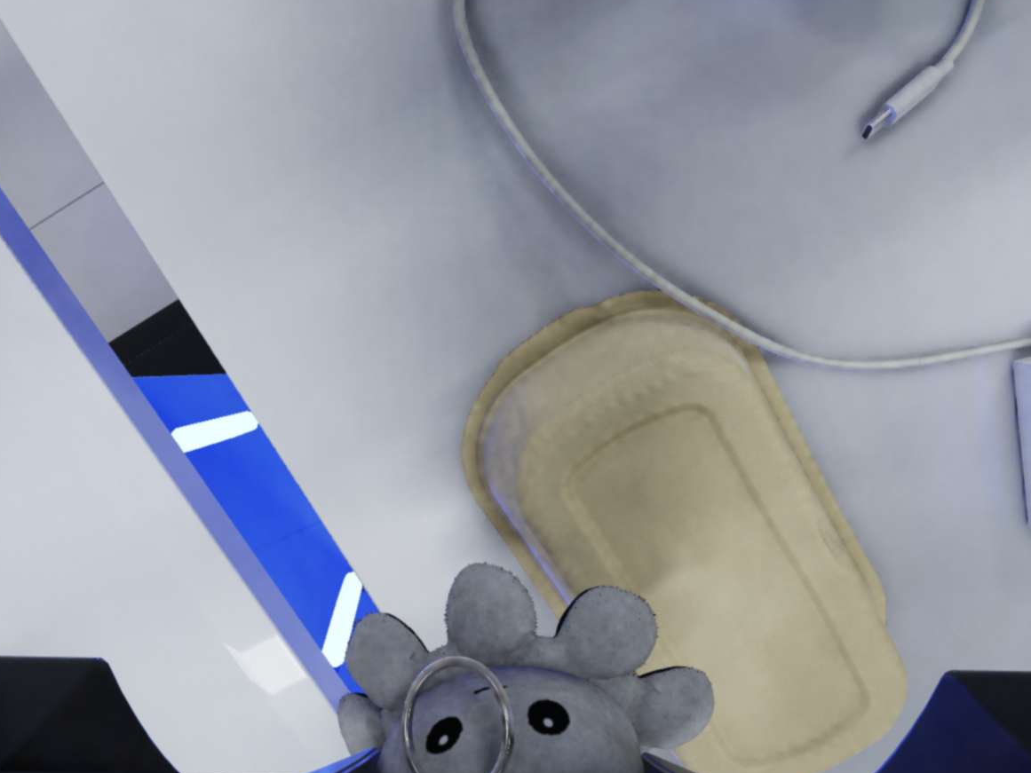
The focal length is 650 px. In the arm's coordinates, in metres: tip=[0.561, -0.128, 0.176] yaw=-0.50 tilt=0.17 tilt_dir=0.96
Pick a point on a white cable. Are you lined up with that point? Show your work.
White cable: pixel (685, 300)
Going straight down, the gripper lands at: (501, 566)
Offset right in the image ~ 0.058 m
Offset up in the image ~ 0.103 m
Image right, in the arm's axes = (cos(yaw), sin(yaw)) = (cos(-0.50), sin(-0.50)) = (0.878, -0.479)
Image up, in the arm's axes = (-sin(yaw), cos(yaw)) = (0.479, 0.878)
Move = offset right * image right + offset up * image up = 0.058 * (0.878, -0.479) + 0.103 * (0.479, 0.878) = (0.100, 0.063) m
New position = tip + move = (0.561, -0.128) + (0.100, 0.063) = (0.661, -0.065) m
Distance to move = sqrt(0.100**2 + 0.063**2) = 0.118 m
Lined up (within 0.02 m)? 0.118 >= 0.02, so no
